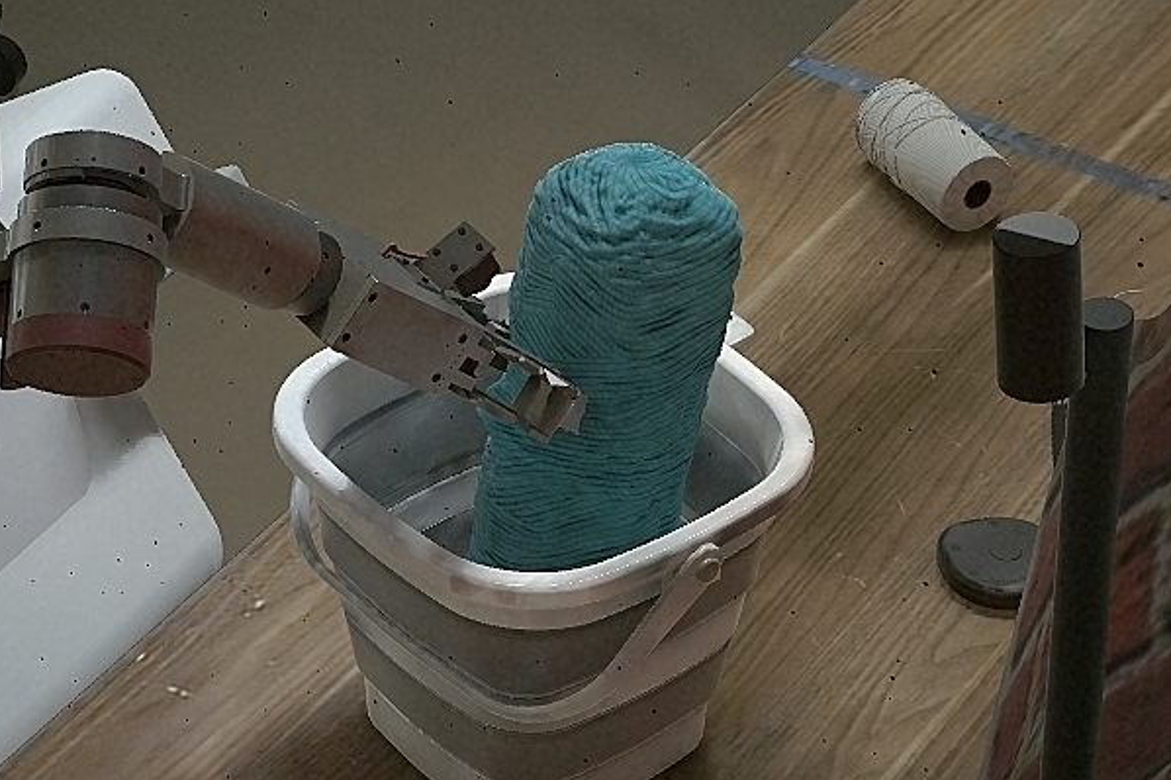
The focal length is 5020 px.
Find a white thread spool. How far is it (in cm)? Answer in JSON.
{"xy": [923, 140], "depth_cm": 303.5}
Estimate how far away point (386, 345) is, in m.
2.390
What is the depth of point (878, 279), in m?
3.003
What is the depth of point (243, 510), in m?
4.227
